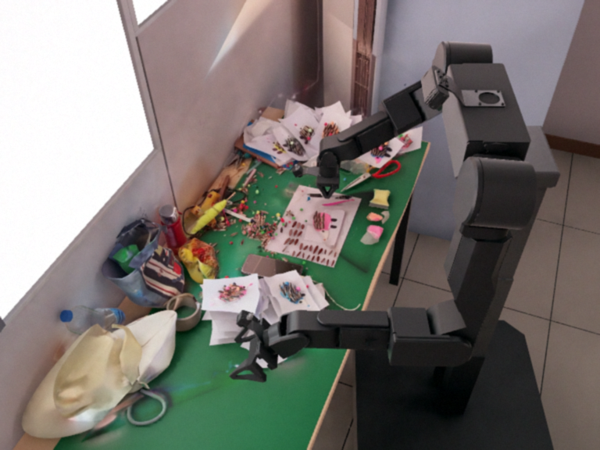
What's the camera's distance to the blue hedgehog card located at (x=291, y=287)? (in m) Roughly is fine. 1.6 metres.
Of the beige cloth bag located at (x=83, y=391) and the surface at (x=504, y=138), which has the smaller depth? The surface at (x=504, y=138).
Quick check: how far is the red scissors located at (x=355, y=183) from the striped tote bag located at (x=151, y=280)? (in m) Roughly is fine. 0.7 metres.
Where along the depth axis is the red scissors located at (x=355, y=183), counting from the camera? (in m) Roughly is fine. 1.9 metres.
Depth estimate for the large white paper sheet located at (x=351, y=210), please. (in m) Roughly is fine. 1.9 metres.
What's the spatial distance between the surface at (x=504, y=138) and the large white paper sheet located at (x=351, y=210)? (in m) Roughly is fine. 0.8 metres.
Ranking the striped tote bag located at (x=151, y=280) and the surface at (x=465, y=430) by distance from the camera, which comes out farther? The surface at (x=465, y=430).
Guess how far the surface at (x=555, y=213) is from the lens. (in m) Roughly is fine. 2.9 metres.
